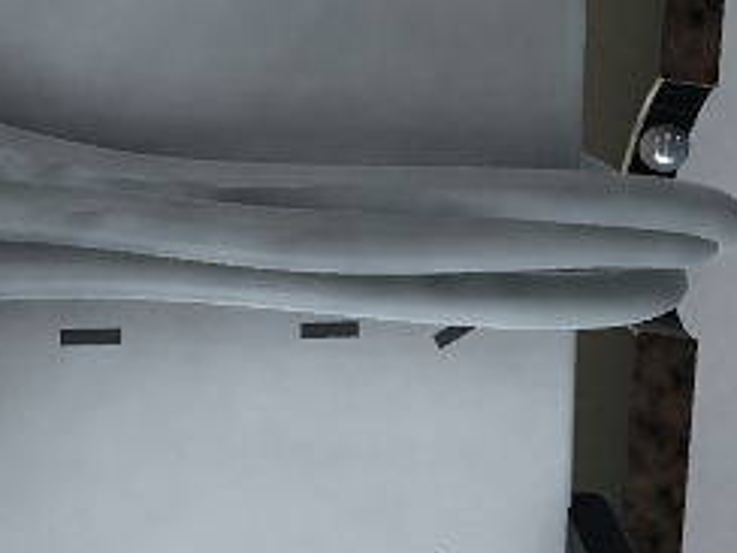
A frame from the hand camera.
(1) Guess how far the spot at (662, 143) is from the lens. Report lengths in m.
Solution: Approximately 0.197 m.
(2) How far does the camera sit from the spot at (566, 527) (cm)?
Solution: Approximately 13.0 cm.
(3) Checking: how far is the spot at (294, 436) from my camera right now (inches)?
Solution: Approximately 4.7 in.
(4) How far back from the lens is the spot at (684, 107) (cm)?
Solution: Approximately 19.9 cm.
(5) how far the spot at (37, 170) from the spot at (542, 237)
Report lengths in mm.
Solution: Approximately 51 mm.
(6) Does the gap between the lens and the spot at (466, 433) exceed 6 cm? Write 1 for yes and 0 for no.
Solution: 1
